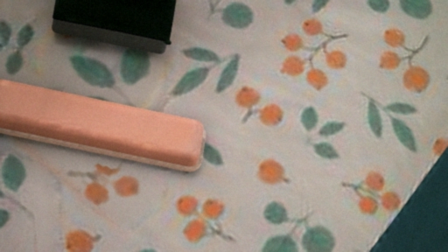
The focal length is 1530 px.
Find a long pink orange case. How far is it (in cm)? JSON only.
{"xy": [21, 111], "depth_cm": 138.4}
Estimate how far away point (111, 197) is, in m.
1.38
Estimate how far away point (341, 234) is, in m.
1.41
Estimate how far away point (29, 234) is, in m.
1.35
